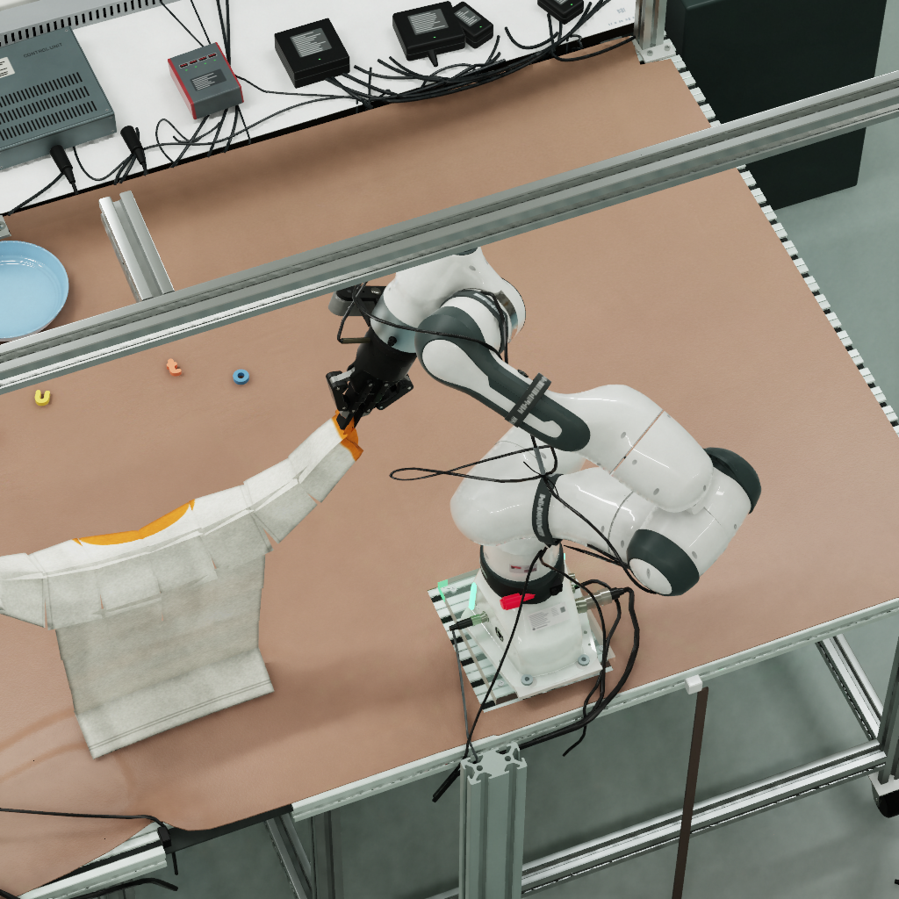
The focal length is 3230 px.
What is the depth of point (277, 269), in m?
3.694
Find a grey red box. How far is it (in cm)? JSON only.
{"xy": [204, 64], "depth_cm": 540.1}
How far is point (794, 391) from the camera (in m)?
5.043
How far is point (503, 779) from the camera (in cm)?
424.0
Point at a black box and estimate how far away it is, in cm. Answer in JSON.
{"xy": [298, 46], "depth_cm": 543.5}
